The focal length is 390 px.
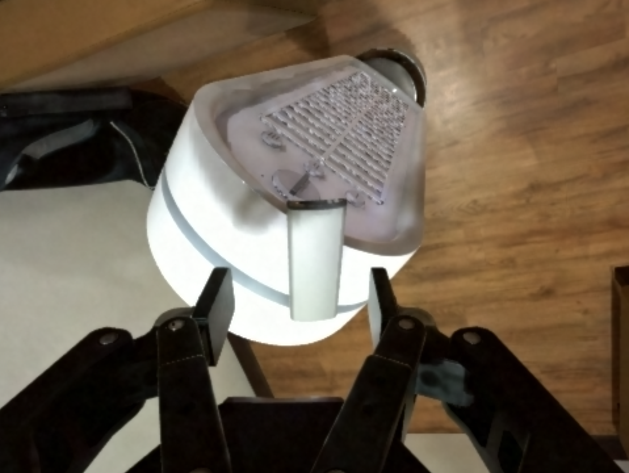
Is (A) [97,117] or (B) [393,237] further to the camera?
(A) [97,117]

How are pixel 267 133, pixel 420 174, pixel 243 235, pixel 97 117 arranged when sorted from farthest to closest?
pixel 97 117
pixel 420 174
pixel 267 133
pixel 243 235

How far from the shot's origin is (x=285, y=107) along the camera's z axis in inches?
14.80

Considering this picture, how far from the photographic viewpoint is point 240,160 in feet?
0.852

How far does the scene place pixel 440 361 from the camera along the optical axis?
114 mm

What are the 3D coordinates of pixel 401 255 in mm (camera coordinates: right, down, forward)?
(58, 13, 260)

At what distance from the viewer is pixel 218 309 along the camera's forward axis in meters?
0.143

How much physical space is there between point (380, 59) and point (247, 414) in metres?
0.860

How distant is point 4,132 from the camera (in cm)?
72.7

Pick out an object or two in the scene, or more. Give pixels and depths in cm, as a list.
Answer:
- white remote control (310, 284): 23.4 cm

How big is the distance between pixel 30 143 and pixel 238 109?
697 millimetres

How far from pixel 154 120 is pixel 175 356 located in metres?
1.096

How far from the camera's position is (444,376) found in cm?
11.5

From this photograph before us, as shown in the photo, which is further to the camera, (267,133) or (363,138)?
(363,138)

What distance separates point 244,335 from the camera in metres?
0.278

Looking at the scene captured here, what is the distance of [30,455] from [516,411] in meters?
0.106

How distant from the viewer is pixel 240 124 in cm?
30.1

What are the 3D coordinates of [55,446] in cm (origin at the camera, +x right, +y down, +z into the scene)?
(-6.6, 5.3, 10.1)
